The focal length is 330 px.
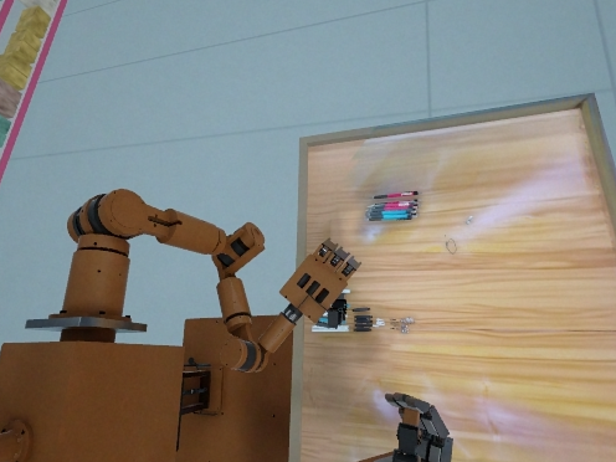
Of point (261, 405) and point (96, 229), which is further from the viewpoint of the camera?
point (261, 405)

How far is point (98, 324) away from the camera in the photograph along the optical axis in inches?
20.30

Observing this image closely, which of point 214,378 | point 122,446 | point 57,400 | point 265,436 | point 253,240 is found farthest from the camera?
point 214,378

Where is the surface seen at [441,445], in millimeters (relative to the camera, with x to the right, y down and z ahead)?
(259, 425, 632)

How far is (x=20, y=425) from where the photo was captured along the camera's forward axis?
1.422 feet

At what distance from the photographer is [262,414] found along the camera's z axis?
1204 millimetres

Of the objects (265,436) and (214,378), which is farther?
(214,378)

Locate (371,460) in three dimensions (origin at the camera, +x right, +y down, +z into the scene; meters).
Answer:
(0.130, 0.480, 0.656)

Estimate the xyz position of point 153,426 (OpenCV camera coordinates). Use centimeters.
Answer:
(-30.9, 39.1, 60.1)

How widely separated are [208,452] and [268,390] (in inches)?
13.42

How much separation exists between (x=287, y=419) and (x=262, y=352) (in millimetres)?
590

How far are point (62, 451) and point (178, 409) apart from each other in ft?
0.912

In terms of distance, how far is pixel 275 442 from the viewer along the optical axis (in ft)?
3.800

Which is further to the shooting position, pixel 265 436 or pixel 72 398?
pixel 265 436

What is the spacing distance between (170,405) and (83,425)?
0.219 meters

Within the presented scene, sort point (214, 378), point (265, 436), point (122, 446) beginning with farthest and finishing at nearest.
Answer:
1. point (214, 378)
2. point (265, 436)
3. point (122, 446)

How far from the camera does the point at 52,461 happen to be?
1.346 ft

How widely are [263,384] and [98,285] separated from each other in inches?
34.24

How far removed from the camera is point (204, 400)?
47.90 inches

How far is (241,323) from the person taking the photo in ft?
2.532

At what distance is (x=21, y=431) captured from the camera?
1.409 feet

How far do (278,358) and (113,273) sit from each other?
32.93 inches

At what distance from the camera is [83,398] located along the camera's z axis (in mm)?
468
